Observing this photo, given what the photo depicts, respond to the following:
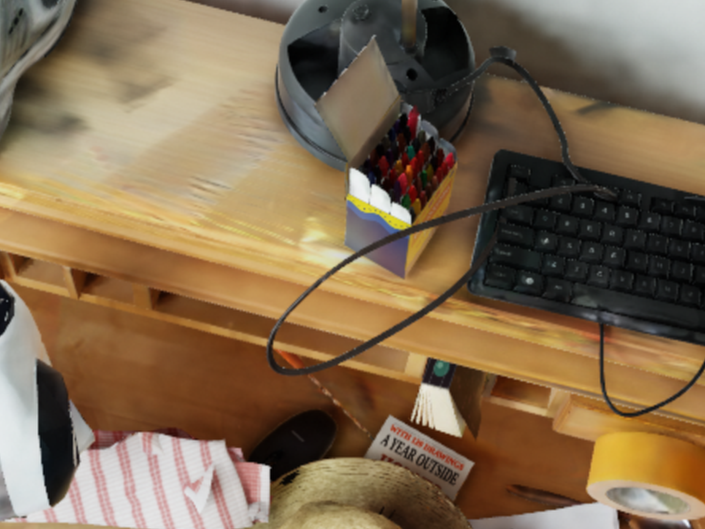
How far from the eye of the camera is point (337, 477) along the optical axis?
1421mm

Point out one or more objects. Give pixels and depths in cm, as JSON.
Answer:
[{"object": "tape roll", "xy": [648, 471], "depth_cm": 123.8}, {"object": "black cord", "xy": [458, 286], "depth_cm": 106.6}]

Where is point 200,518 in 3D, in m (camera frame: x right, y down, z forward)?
(-0.152, 0.255, 1.368)

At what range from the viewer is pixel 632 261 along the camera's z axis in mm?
1079

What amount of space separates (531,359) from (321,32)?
31.8cm

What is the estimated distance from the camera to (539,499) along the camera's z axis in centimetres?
144.3

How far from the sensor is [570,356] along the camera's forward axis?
3.649ft

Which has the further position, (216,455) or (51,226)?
(216,455)

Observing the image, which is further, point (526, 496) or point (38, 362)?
point (526, 496)

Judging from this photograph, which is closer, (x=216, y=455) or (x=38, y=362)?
(x=38, y=362)

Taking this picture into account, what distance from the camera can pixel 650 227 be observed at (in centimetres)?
109.1

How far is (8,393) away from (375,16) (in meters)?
0.404

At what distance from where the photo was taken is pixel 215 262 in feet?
3.709

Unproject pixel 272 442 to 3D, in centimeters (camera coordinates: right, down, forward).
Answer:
(-8.4, 18.7, 142.9)

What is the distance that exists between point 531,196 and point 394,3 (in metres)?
0.200

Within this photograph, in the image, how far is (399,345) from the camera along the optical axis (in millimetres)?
1126

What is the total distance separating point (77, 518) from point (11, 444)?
40.4 cm

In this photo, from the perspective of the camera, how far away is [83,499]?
1.369 meters
